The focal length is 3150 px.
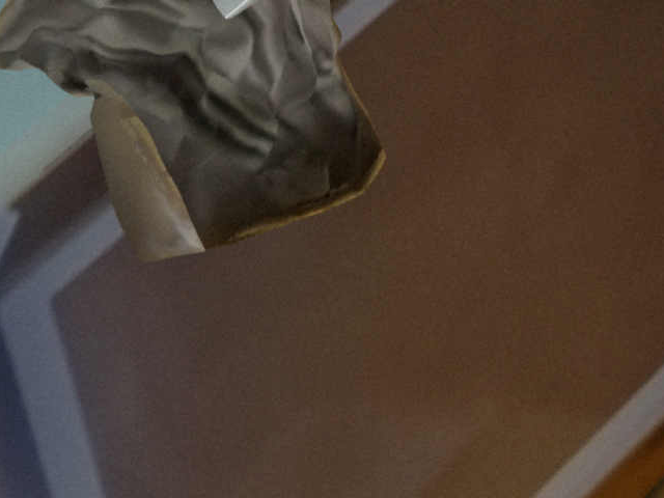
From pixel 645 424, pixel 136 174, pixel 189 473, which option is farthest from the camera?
pixel 645 424

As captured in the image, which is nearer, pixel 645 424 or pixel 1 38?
pixel 1 38

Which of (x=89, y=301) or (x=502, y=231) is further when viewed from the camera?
(x=502, y=231)

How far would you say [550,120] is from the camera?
115.0 centimetres

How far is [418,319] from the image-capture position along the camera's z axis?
1.126 m

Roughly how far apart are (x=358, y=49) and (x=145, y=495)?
0.163m

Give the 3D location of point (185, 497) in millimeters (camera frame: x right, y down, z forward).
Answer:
(-49, 83, 1050)

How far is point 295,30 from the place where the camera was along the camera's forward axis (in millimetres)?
981

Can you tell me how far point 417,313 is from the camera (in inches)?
44.27

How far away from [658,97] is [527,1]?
112mm

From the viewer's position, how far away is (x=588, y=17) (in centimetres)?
114.7

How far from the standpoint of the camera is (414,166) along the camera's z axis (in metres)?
1.090

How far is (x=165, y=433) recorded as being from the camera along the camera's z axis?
1029mm

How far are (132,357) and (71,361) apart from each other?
0.097 ft

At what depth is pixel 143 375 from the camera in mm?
1009

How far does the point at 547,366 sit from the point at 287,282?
0.184 m

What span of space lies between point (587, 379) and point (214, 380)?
23.8 cm

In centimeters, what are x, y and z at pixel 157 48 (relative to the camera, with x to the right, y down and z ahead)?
(-5.3, -6.1, 95.6)

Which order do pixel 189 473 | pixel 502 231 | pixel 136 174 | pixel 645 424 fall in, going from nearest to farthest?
pixel 136 174 → pixel 189 473 → pixel 502 231 → pixel 645 424

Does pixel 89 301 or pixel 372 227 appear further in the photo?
pixel 372 227

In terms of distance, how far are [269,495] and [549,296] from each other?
0.525ft

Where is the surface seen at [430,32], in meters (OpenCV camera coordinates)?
(0.033, -0.074, 1.070)

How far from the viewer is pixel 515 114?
113.0cm
